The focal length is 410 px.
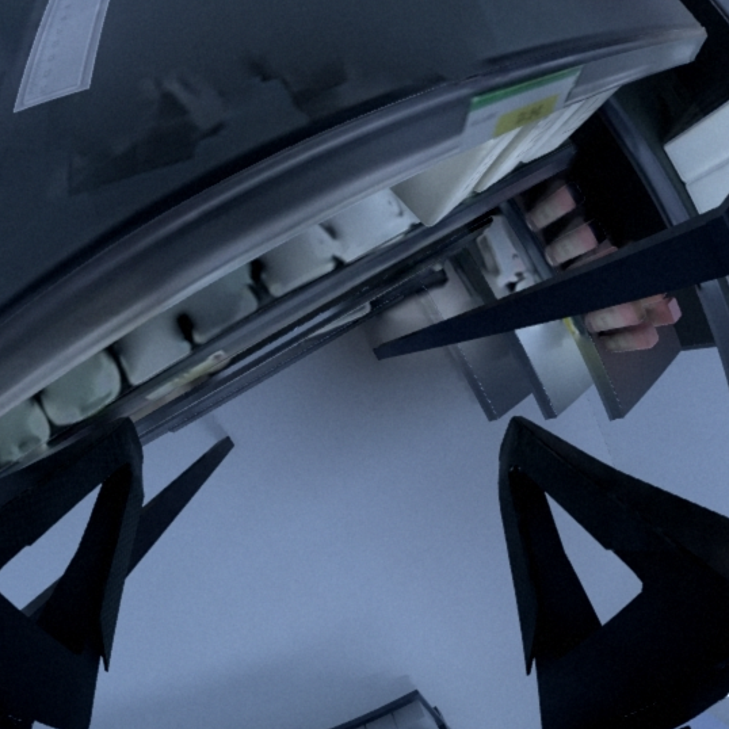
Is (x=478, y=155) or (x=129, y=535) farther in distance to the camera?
(x=478, y=155)

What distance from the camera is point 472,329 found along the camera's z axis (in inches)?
26.61

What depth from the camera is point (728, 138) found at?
36.4 cm

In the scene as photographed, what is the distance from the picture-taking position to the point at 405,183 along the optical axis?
1.184ft

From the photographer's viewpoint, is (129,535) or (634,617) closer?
(634,617)

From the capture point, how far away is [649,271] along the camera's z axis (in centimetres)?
29.3

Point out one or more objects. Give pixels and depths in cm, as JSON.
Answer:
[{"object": "white box", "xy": [695, 147], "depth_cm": 42.3}]

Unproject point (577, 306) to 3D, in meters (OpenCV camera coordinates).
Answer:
(0.234, -0.058, 0.409)

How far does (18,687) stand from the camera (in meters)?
0.037

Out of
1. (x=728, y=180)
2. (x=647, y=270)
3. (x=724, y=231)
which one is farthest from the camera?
(x=728, y=180)

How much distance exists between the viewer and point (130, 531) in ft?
0.275

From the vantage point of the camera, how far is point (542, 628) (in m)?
0.075

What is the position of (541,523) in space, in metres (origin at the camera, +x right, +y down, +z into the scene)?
(0.043, 0.038, 0.089)

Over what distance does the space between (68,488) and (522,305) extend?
524mm

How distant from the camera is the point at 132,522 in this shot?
3.35 inches

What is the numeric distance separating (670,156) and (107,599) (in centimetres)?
78.0

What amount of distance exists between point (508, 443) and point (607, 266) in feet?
1.065

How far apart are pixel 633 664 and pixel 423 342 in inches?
35.10
